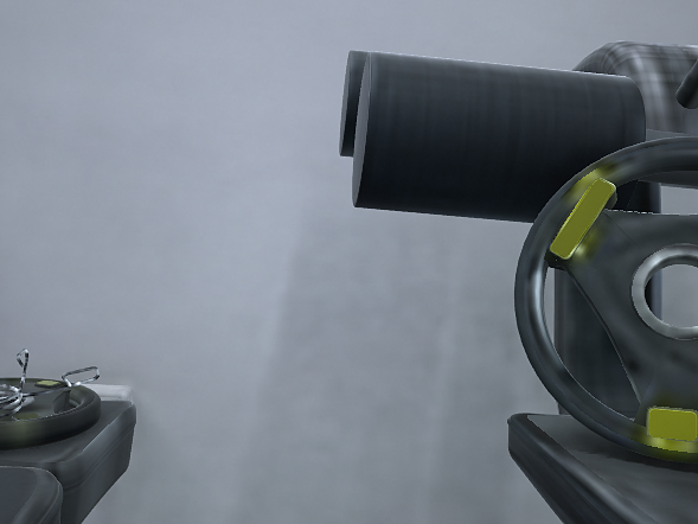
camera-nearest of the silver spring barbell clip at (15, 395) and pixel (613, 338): Pixel (613, 338)
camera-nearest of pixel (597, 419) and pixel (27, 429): Pixel (597, 419)
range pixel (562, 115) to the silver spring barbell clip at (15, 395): 0.580 m
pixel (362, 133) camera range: 0.675 m
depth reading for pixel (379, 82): 0.645 m
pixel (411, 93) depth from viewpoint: 0.644 m
